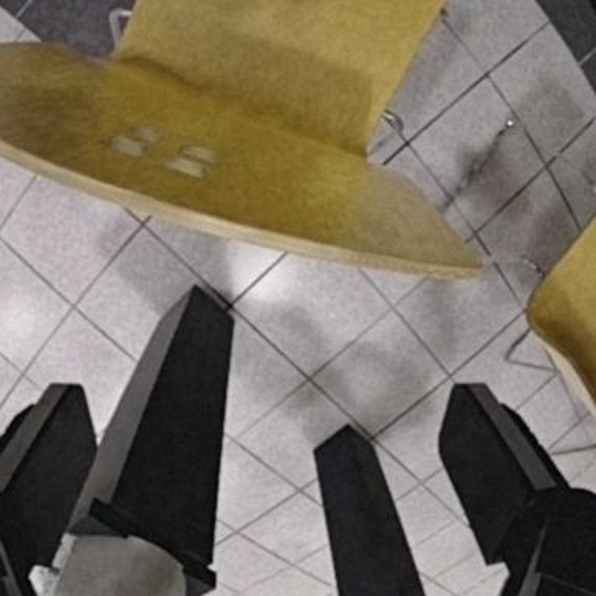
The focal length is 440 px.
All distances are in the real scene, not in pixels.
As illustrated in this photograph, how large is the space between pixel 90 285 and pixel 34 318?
0.676ft

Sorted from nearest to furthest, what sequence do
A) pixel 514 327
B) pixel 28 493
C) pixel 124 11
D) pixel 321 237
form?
pixel 28 493, pixel 321 237, pixel 124 11, pixel 514 327

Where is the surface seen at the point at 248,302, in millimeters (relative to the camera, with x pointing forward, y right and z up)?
(1094, -125, -11)

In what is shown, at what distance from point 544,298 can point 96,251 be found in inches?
39.18

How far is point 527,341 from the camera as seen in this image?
1216mm

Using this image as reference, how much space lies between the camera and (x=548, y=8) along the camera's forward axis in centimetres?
89.1

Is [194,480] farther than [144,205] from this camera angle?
Yes

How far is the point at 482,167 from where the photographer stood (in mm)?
1033

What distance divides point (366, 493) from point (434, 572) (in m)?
1.029

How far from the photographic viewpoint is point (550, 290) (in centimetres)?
68.1

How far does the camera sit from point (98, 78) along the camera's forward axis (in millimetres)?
323

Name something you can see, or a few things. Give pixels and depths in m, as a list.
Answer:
- wooden chair (186, 113): 0.347 m

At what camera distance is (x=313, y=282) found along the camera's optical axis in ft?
3.585

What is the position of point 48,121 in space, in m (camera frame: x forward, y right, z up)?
(0.211, -0.142, 0.107)

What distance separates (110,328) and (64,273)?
0.640 ft

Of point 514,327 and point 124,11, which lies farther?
point 514,327

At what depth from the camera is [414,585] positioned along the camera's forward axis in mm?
761

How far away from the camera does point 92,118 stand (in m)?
0.247
